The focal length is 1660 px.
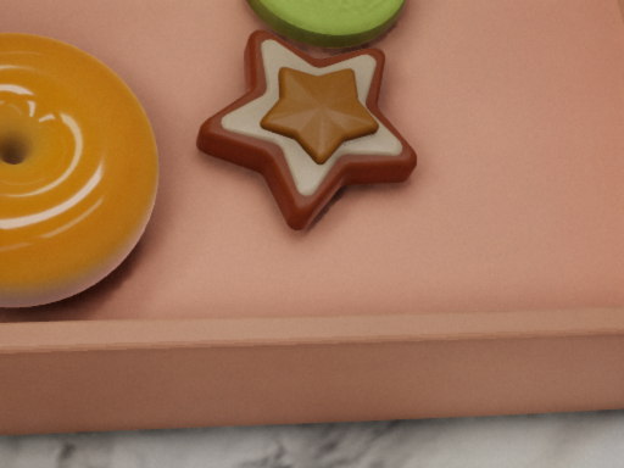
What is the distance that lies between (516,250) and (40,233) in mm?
121

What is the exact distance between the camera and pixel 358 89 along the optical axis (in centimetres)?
41.0

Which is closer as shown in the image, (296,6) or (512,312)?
(512,312)

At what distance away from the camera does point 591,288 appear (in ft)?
1.349

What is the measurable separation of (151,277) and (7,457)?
0.053 metres

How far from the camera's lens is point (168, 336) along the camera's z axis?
360 millimetres

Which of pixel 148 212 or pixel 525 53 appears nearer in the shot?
pixel 148 212

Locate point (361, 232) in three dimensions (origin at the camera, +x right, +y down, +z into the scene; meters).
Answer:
(0.012, 0.000, 0.406)

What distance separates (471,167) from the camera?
0.421 m

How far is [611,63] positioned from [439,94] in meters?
0.050

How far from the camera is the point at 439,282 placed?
0.404 m

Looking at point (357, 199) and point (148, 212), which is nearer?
point (148, 212)

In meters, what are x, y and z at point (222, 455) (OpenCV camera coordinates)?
(-0.021, 0.052, 0.393)

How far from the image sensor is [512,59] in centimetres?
43.9

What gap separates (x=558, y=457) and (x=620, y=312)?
4.6 cm

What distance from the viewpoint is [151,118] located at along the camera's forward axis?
0.409 m

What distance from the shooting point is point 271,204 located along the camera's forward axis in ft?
1.327

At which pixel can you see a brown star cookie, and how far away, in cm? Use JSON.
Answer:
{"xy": [316, 137], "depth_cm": 39.7}
